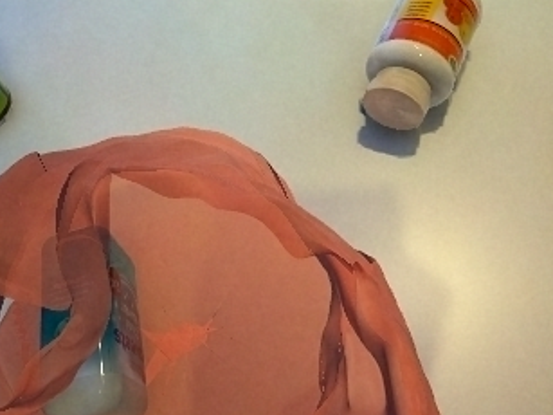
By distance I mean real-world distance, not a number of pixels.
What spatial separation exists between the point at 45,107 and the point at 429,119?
0.29m

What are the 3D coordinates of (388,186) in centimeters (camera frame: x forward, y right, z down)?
(36.4, 7.0, -1.4)

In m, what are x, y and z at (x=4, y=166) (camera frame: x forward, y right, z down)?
(0.406, -0.201, -0.030)

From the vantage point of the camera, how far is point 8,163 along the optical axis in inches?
16.02

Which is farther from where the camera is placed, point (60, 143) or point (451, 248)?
point (60, 143)

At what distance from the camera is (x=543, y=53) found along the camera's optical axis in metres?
0.40

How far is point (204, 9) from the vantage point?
460mm

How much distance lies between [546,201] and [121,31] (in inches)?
13.40

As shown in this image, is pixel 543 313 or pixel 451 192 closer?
pixel 543 313

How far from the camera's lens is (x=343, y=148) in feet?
1.25

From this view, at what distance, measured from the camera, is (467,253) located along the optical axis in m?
0.34

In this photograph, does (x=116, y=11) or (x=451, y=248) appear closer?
(x=451, y=248)

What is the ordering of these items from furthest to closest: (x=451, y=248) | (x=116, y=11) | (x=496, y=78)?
(x=116, y=11), (x=496, y=78), (x=451, y=248)

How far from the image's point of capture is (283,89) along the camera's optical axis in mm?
411

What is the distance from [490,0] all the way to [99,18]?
1.027ft

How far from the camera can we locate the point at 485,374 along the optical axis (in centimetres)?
30.7

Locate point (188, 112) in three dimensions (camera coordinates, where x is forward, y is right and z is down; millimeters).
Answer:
(411, -65, -70)

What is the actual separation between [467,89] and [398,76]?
75mm

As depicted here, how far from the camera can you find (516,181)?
357 mm

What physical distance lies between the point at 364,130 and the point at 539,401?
187mm

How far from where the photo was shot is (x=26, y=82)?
44.4 centimetres

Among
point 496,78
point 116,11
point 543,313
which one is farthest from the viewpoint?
point 116,11
